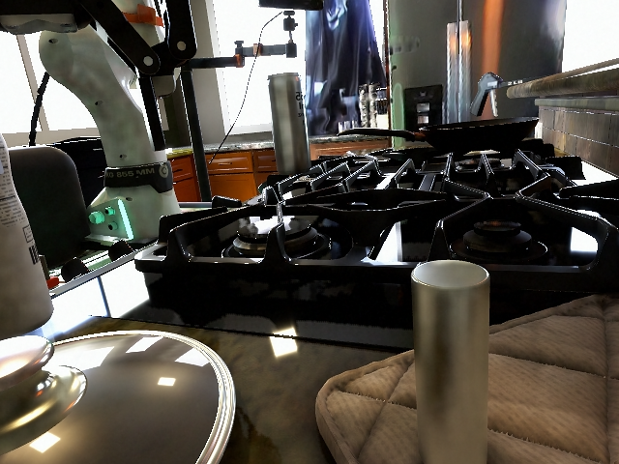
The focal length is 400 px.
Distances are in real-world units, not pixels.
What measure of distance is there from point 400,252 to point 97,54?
1.921 feet

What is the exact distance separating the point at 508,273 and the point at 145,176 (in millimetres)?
651

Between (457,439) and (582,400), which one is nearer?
(457,439)

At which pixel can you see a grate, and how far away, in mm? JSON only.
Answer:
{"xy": [361, 267], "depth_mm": 304}

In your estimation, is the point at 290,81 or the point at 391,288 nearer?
the point at 391,288

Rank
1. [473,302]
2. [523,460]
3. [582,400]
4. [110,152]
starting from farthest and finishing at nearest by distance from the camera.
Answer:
[110,152] > [582,400] > [523,460] > [473,302]

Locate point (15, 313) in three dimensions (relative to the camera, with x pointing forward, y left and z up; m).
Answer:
(0.298, 0.222, -0.062)

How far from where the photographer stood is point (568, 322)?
0.736ft

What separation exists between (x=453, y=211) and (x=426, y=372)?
368 millimetres

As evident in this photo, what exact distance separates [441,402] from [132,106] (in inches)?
28.58

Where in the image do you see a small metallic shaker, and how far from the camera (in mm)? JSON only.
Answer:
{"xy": [444, 292], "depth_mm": 122}

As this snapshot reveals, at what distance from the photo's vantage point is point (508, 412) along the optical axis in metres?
0.170

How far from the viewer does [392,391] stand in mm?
193

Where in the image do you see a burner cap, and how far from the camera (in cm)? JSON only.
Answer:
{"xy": [499, 228], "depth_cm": 35.7}

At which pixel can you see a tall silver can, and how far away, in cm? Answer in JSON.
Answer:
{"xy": [291, 152], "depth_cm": 62.7}

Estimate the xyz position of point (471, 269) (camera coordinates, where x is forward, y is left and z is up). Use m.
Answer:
(0.133, -0.053, -0.012)

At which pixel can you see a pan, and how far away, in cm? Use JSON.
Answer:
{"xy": [454, 132], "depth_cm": 67.7}

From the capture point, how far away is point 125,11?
2.251ft

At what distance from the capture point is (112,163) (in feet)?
2.409

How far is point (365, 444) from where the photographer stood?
0.166 meters

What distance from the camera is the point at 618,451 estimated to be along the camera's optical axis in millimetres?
150

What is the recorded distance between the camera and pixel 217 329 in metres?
0.287
